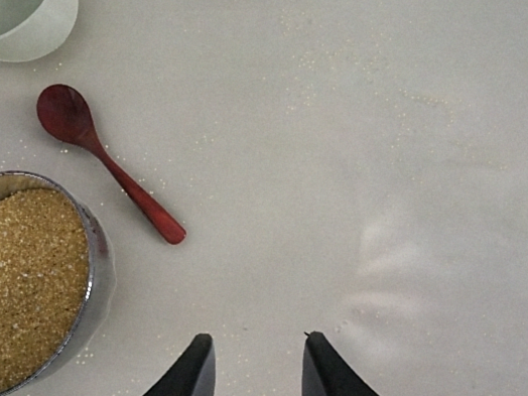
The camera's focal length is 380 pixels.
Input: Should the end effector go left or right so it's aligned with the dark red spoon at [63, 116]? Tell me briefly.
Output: Left, I think.
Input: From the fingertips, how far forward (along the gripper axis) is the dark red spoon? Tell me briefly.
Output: Roughly 24.1 centimeters ahead of the tips.
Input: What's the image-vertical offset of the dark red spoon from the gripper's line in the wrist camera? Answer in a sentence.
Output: Go 7.4 centimeters up.
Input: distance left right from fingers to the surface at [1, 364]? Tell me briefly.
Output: 15.7 centimeters left, approximately.
